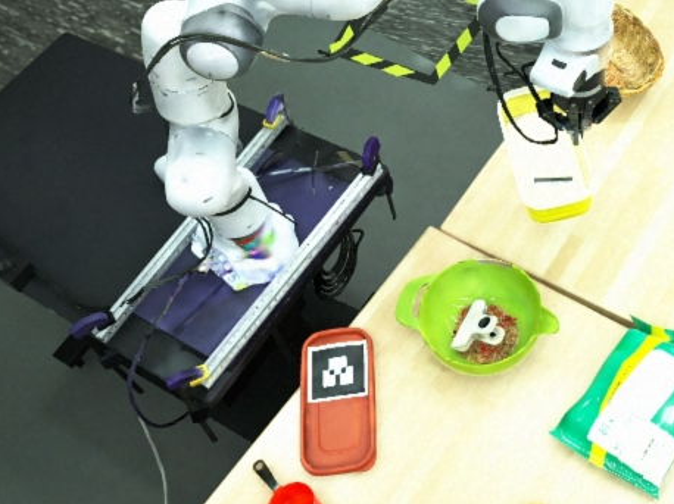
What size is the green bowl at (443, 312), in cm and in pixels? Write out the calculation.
Physical size ~ 19.2 cm
Edge pixels: (429, 350), (524, 271)
Apparent size = sqrt((524 - 429)**2 + (350 - 271)**2) = 124 px
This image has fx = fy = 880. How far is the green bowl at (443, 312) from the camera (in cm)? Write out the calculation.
Distance from the camera = focal length * physical size / apparent size = 880 * 19.2 / 124 = 136.3 cm
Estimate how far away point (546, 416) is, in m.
1.289
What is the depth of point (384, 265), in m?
2.652
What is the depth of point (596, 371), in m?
1.318
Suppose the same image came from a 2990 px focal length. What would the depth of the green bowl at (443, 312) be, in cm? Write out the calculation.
Distance from the camera = focal length * physical size / apparent size = 2990 * 19.2 / 124 = 463.0 cm
